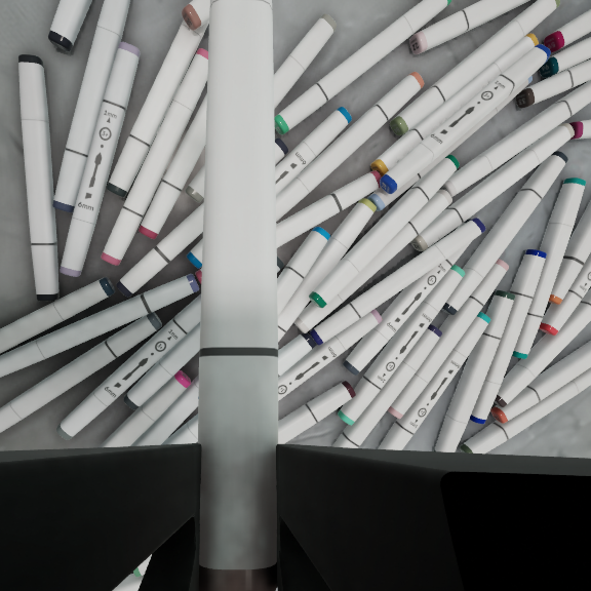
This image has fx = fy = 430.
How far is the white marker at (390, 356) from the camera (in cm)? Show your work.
Physical span ≈ 15.2 cm
Edges: (343, 420), (458, 266)
Span in the image = √((458 − 343)² + (420 − 266)²) = 192 px
Depth = focal length × physical span ÷ span in the image = 430 × 15.2 ÷ 192 = 34.0 cm
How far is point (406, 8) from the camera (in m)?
0.310
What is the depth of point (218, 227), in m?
0.080
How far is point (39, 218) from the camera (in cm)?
27.7
